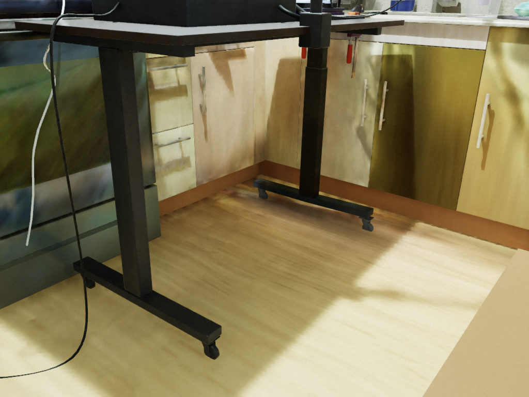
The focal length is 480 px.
Q1. wondering how long the cabinet door at (421, 76) is
Tell me briefly.
A1. The object referred to as the cabinet door at (421, 76) is roughly 2.1 feet long.

Q2. What would you say the width of the cabinet door at (421, 76) is? Tell me briefly.
A2. Measured across, the cabinet door at (421, 76) comes to 1.3 feet.

Q3. How much distance separates the camera from the cabinet door at (421, 76)? Tell me briefly.
A3. Looking through the camera, the cabinet door at (421, 76) is about 6.3 feet away.

